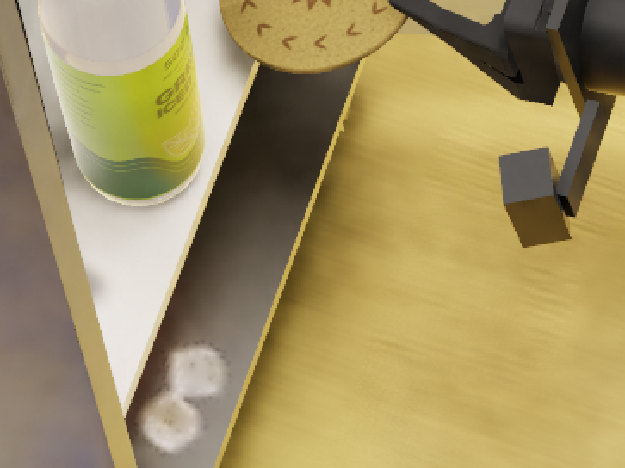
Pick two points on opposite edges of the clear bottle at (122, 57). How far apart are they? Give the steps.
Real size ≈ 6.1 cm
Opposite edges: (51, 72), (192, 44)
Size in the image = √((192 - 51)² + (72 - 44)²) = 144 px
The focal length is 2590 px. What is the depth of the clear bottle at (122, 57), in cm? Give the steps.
Distance = focal length × real size / size in the image = 2590 × 6.1 / 144 = 109.7 cm
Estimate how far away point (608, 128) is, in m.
1.59
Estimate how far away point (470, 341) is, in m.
1.52
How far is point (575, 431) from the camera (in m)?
1.50
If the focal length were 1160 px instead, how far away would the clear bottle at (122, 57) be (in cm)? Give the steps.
Distance = focal length × real size / size in the image = 1160 × 6.1 / 144 = 49.1 cm
